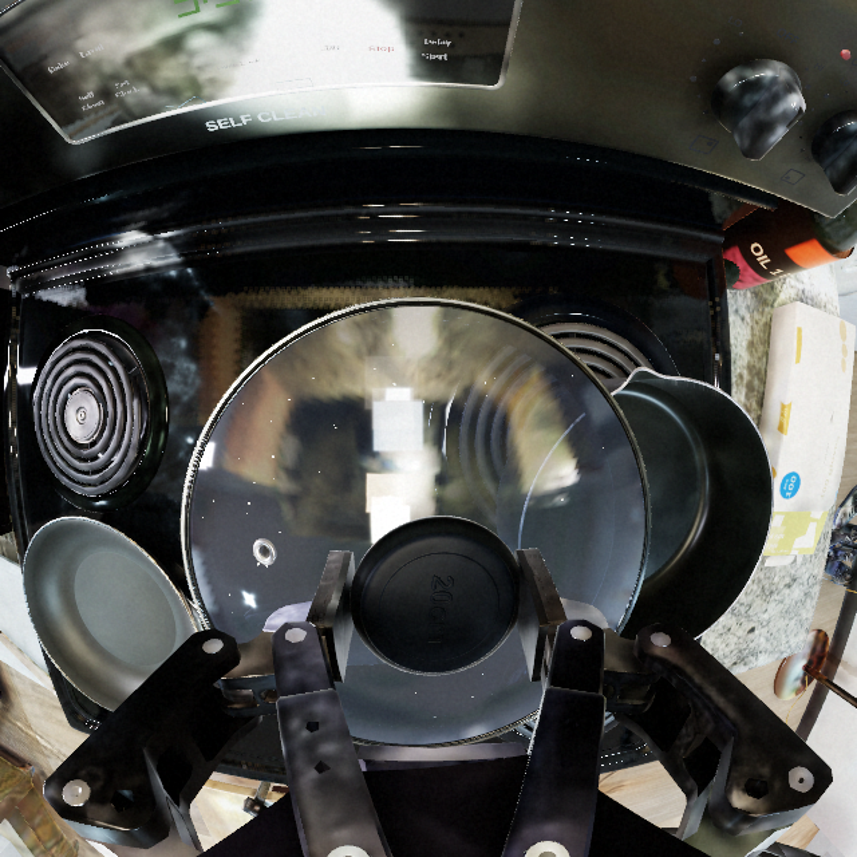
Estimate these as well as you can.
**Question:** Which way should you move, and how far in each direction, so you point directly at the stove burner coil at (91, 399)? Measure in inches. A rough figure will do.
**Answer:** left by 12 in and up by 1 in

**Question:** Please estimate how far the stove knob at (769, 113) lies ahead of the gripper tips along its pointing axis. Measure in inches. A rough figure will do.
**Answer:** 1 in

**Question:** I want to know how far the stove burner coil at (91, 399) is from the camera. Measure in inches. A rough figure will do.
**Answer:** 13 in

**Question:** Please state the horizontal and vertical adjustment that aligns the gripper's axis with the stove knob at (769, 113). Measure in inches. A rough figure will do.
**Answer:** right by 6 in and up by 7 in

